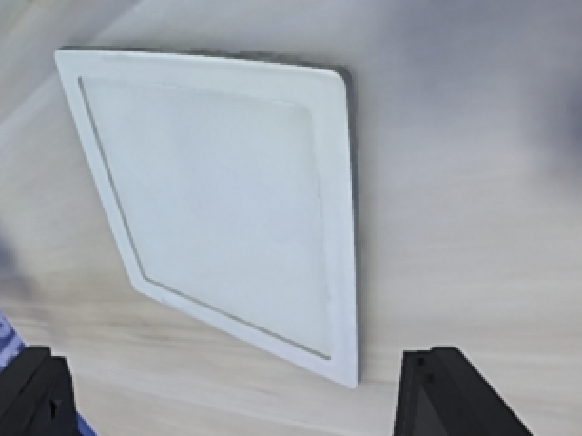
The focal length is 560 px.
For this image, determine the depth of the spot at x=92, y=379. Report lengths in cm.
37.6
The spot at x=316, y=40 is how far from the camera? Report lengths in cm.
12.4
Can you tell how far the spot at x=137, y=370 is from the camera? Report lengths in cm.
30.6
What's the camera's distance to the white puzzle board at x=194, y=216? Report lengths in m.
0.183
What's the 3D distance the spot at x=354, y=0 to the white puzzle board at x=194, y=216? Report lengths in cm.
9.5
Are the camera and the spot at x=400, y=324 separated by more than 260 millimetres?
no
